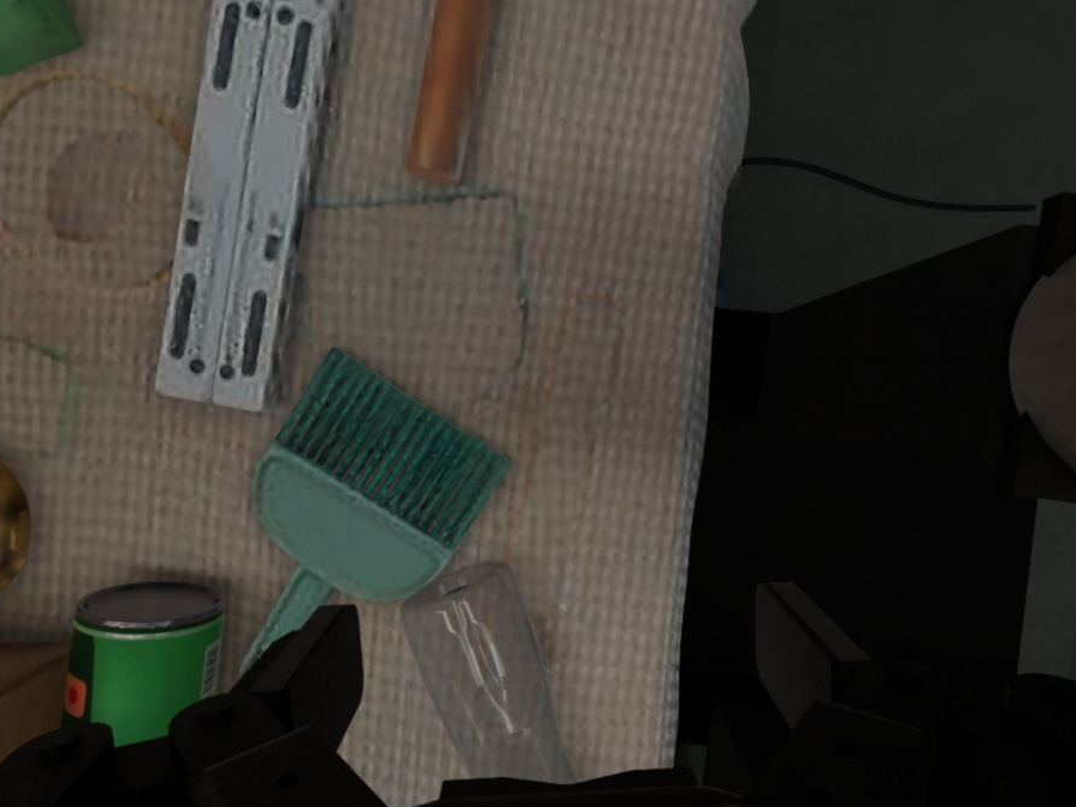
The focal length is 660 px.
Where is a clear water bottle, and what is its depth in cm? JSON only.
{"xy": [499, 691], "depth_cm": 32.8}
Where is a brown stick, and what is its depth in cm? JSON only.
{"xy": [472, 8], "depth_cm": 34.7}
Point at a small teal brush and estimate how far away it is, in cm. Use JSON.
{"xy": [299, 503], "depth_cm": 37.5}
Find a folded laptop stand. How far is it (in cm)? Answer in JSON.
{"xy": [206, 332], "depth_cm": 36.5}
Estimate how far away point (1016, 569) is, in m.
0.962
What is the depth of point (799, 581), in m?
0.965
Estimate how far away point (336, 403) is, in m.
0.377
